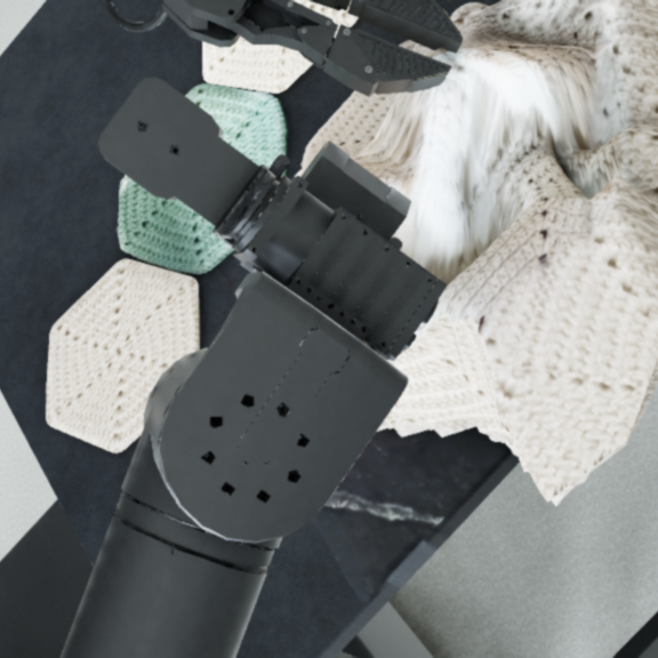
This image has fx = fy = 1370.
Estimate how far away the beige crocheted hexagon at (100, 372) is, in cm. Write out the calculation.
True size ~ 15.7 cm
Endpoints: (61, 430), (171, 270)
Size in the image = sqrt((171 - 61)**2 + (430 - 270)**2) = 194 px
Distance from the camera = focal length * true size / size in the image = 1370 * 15.7 / 194 = 110.9 cm
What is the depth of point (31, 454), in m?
2.163
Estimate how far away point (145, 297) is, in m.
1.103
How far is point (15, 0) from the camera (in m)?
2.632
